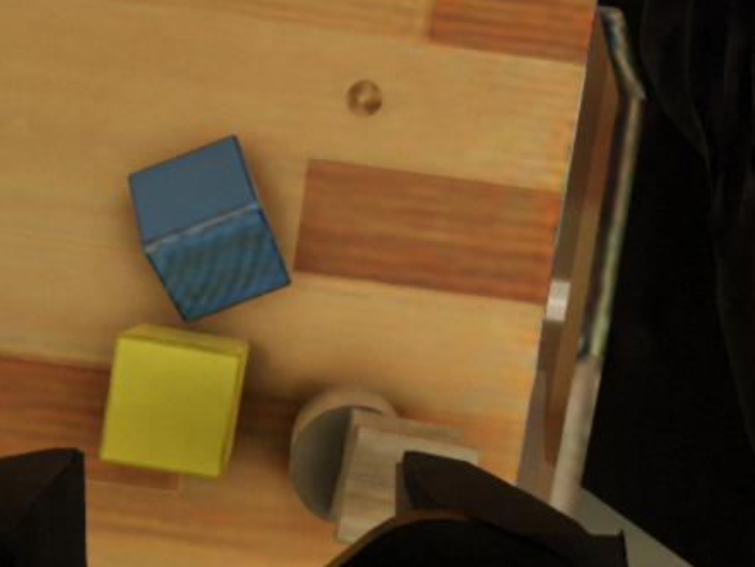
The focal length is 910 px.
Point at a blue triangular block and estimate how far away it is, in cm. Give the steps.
Pixel: (211, 208)
Edges: (175, 155), (232, 306)
Size in the image = sqrt((232 - 175)**2 + (306 - 155)**2) = 161 px
Actual size ~ 3.9 cm
Depth = focal length * actual size / size in the image = 910 * 3.9 / 161 = 22.0 cm
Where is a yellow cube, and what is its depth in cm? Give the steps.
Pixel: (192, 423)
Edges: (108, 389), (237, 411)
Size in the image = sqrt((237 - 108)**2 + (411 - 389)**2) = 131 px
Actual size ~ 3.0 cm
Depth = focal length * actual size / size in the image = 910 * 3.0 / 131 = 20.8 cm
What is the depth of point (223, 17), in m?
0.221
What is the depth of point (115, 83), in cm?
22.3
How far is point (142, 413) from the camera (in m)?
0.204
